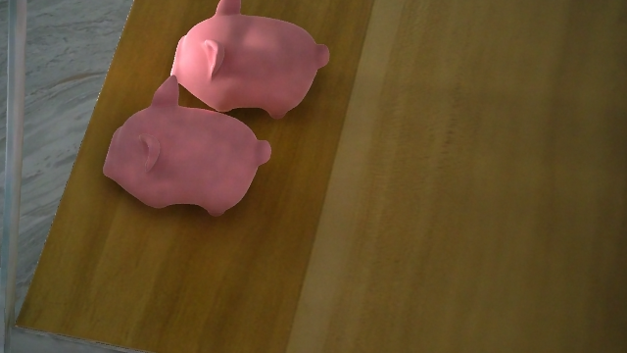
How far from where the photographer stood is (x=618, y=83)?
0.764m

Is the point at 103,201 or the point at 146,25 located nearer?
the point at 103,201

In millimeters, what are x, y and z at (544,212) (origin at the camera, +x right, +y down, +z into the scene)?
(72, 11, 716)

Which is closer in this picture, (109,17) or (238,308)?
(238,308)

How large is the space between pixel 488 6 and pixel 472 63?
0.102ft

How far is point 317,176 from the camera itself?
0.717 m

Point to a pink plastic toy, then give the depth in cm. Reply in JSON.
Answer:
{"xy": [287, 57], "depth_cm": 71.9}

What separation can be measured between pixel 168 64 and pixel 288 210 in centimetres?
7.5

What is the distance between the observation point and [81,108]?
96.7 cm

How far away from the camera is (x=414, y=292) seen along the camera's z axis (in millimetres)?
686

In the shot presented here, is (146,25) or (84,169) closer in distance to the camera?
(84,169)

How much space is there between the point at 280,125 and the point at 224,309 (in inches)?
3.25

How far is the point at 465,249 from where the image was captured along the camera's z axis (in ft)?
2.300

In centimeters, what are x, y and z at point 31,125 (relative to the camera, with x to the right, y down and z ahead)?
(-11.7, -2.1, 95.7)

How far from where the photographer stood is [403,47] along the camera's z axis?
0.766 meters

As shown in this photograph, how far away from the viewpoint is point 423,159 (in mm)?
728

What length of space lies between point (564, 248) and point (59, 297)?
15.6 centimetres

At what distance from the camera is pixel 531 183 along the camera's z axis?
0.725 m
